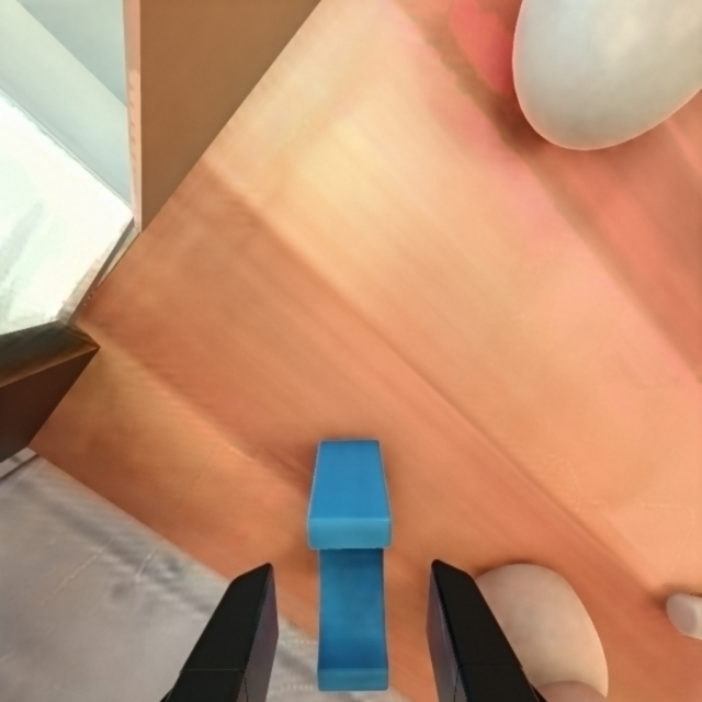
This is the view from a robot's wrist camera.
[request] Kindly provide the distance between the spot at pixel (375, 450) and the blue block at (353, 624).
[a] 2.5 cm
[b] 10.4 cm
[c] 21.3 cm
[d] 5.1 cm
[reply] [d]
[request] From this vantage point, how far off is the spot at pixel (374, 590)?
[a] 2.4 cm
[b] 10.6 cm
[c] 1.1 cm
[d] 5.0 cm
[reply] [b]
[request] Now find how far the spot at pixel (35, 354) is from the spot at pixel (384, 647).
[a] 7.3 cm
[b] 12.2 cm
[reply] [b]
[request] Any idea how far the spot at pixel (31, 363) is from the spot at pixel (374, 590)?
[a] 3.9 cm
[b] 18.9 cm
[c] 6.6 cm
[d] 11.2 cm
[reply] [d]
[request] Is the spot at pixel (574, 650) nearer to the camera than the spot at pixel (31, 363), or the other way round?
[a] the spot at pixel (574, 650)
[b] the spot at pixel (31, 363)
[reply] [b]
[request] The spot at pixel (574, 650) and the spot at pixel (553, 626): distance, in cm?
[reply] 0.7 cm
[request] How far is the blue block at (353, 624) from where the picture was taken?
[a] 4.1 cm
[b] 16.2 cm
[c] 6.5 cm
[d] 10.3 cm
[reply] [d]
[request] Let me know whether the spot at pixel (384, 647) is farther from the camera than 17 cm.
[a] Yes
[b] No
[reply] [b]
